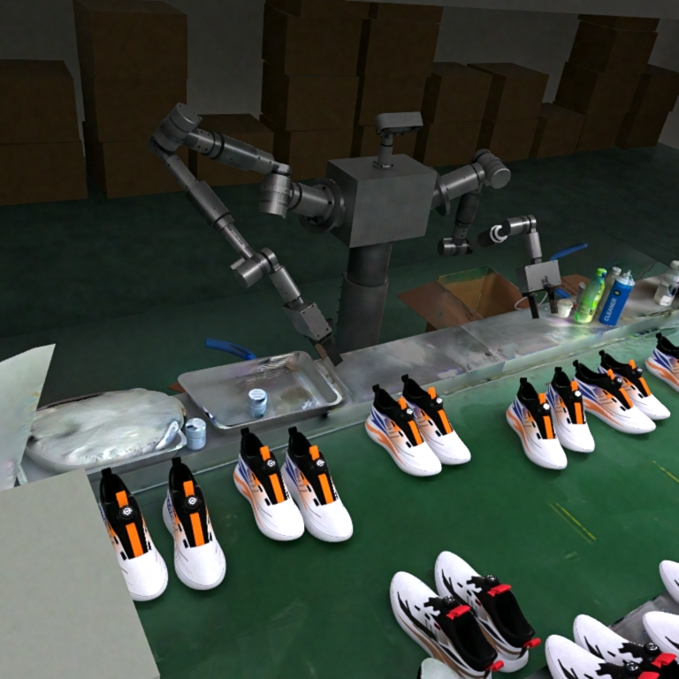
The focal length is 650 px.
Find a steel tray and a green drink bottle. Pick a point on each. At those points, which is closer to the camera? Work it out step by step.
Steel tray: pixel (289, 392), depth ≈ 182.7 cm
Green drink bottle: pixel (588, 301), depth ≈ 230.0 cm
Compare the depths: 182.7 < 230.0
Closer: steel tray
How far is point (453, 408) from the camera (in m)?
1.93
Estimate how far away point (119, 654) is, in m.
0.09
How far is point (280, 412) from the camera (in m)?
1.75
